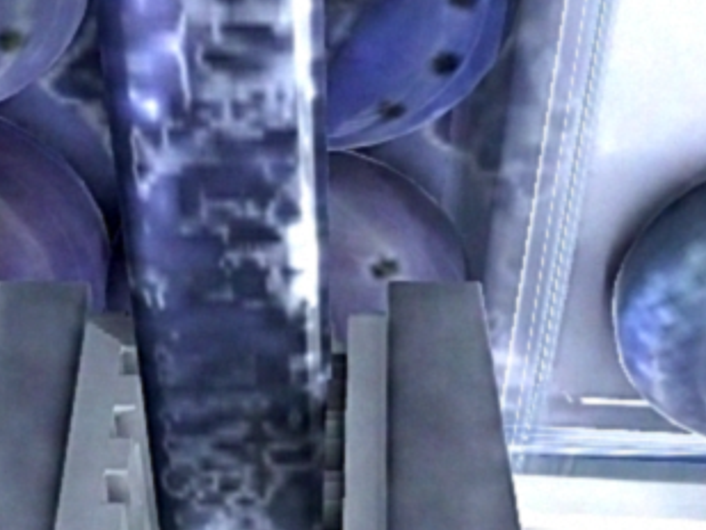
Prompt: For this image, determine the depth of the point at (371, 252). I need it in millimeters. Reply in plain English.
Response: Looks like 155 mm.

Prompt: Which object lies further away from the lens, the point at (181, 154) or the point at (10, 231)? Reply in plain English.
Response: Looks like the point at (10, 231).

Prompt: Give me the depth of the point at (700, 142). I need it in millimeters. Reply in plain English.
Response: It's about 157 mm away.

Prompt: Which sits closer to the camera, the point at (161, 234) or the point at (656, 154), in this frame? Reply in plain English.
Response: It looks like the point at (161, 234) is nearer.

